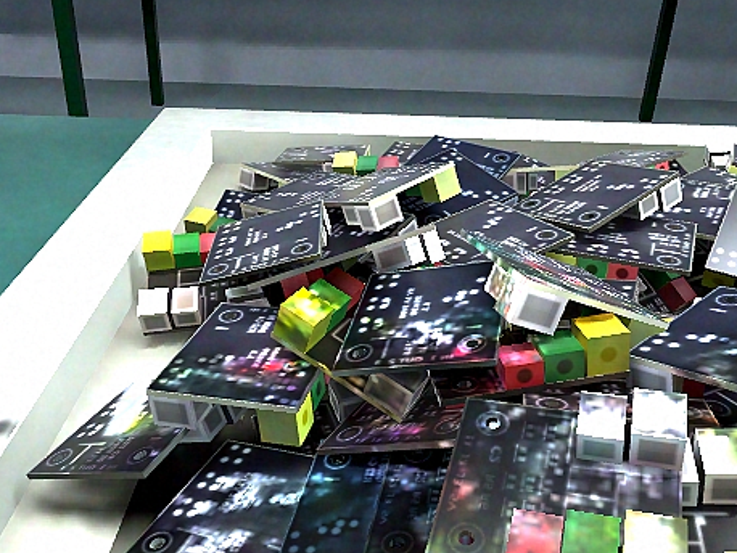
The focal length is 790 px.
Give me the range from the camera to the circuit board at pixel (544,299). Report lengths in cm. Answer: 15.8 cm
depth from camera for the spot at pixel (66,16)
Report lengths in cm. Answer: 199.5 cm
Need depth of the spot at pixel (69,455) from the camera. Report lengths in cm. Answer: 17.9 cm
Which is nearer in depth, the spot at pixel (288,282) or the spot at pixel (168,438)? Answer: the spot at pixel (168,438)
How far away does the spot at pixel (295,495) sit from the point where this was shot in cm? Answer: 16.7 cm
